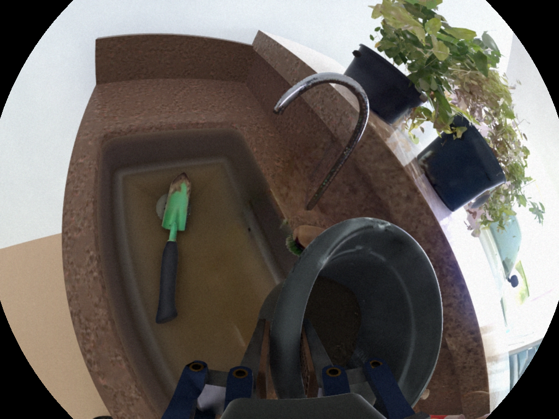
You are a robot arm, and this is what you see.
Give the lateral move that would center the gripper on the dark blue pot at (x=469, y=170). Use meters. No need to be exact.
0.33 to the right

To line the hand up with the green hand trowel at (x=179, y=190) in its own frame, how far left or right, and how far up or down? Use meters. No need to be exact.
0.24 to the left / 0.15 up

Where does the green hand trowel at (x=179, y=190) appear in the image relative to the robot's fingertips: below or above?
Above

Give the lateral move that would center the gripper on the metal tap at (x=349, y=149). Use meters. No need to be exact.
0.12 to the right

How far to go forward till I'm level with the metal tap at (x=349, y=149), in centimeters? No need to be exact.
19

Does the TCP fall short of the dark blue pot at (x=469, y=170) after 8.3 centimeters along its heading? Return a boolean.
True

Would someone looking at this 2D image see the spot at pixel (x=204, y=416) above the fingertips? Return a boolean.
False

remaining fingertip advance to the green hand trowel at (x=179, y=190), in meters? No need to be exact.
0.31

